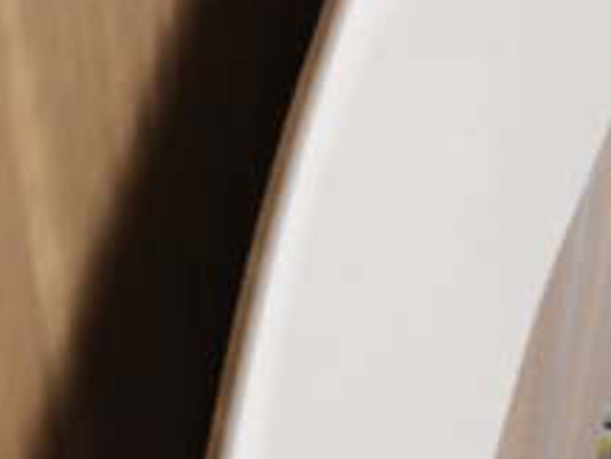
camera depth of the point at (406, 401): 28.5 cm.
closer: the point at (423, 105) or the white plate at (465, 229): The point at (423, 105).
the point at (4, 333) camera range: 12.7 cm.
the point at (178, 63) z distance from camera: 14.9 cm.
